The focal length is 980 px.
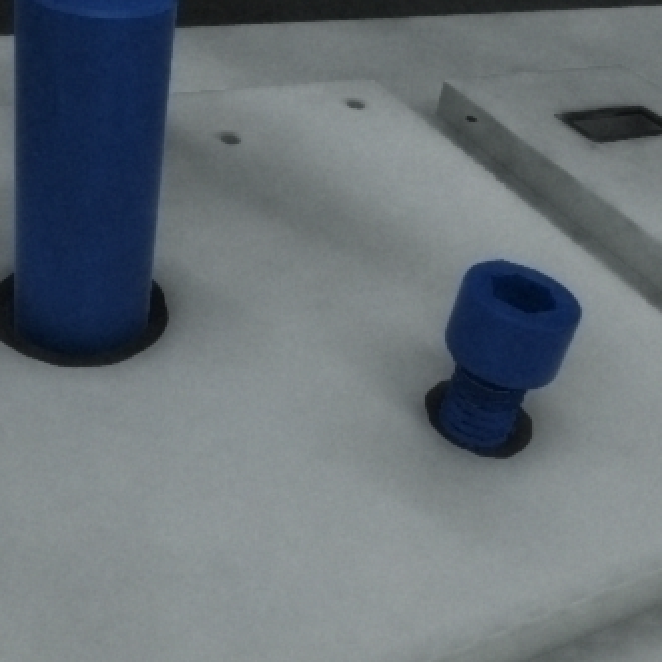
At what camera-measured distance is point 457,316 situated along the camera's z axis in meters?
0.105

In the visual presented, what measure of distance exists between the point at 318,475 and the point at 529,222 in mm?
68

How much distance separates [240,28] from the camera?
0.727 feet

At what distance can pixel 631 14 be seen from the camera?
0.279 meters

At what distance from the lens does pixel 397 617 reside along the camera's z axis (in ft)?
0.304

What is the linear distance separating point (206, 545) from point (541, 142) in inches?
4.44

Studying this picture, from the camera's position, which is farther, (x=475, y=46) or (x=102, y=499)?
(x=475, y=46)

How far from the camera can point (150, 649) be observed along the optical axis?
0.085m

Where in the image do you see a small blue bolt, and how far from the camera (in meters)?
(499,339), 0.101 meters

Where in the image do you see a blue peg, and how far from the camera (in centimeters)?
(66,246), 10.2 centimeters

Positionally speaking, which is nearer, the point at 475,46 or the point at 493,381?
the point at 493,381

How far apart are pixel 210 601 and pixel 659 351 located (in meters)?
0.073

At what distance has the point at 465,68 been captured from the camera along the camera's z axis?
0.226 metres

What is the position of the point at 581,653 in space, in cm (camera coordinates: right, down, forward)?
(2.5, 3.2, 10.5)

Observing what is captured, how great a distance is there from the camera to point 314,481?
104 millimetres

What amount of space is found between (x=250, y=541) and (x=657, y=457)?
0.163ft

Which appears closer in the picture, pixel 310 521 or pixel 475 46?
pixel 310 521

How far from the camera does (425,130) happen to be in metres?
0.175

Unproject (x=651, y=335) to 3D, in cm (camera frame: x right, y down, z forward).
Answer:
(4.3, 0.0, 13.6)
